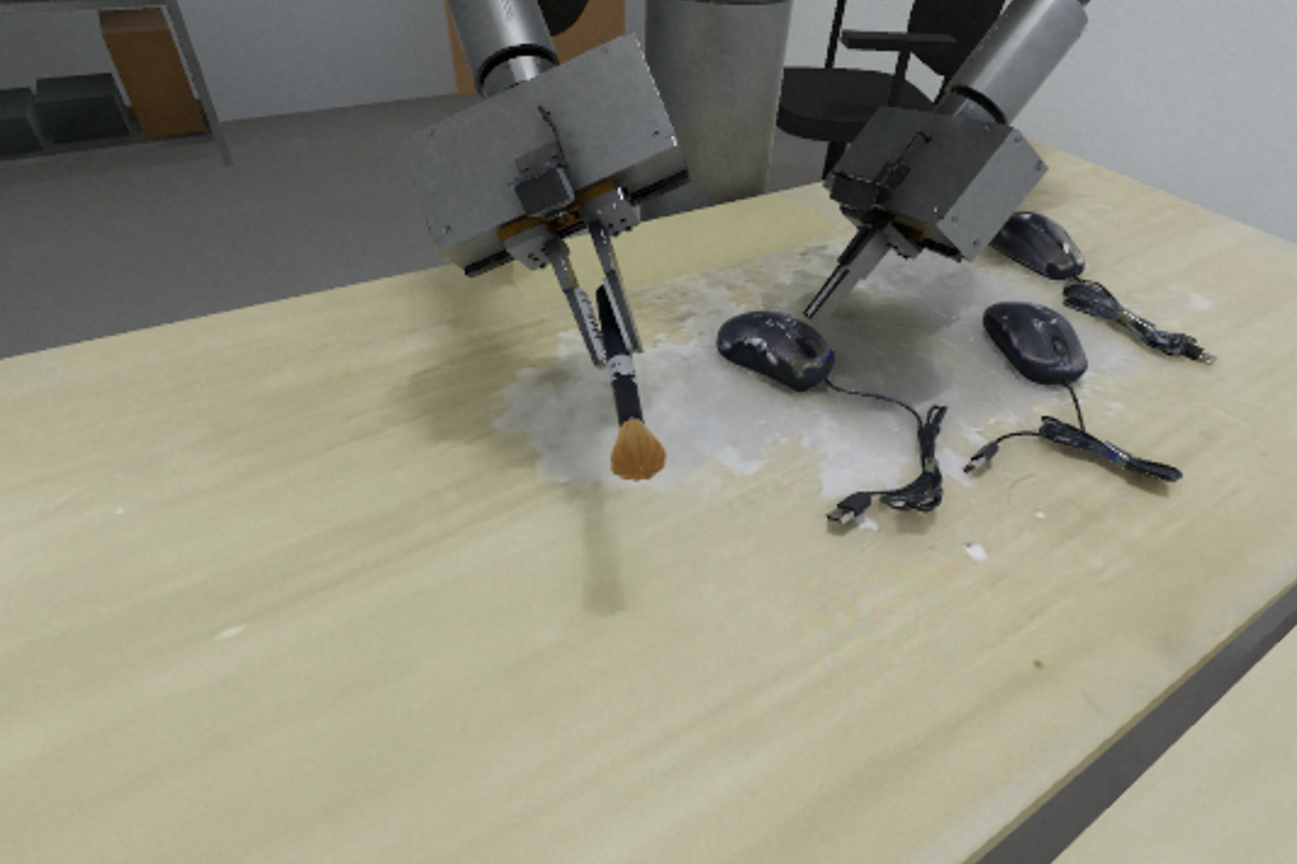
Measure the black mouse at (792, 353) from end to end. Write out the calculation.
Physical size ≈ 9.5 cm
Edges: (725, 322), (831, 371)
Apparent size = √((831 - 725)² + (371 - 322)²) = 117 px
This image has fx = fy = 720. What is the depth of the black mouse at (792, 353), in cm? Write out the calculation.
Depth = focal length · physical size / apparent size = 720 · 9.5 / 117 = 58.5 cm
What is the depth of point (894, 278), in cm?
70.2
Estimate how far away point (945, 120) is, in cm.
48.4
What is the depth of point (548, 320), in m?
0.616
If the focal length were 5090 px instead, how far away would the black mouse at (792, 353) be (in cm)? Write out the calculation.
Depth = focal length · physical size / apparent size = 5090 · 9.5 / 117 = 413.3 cm
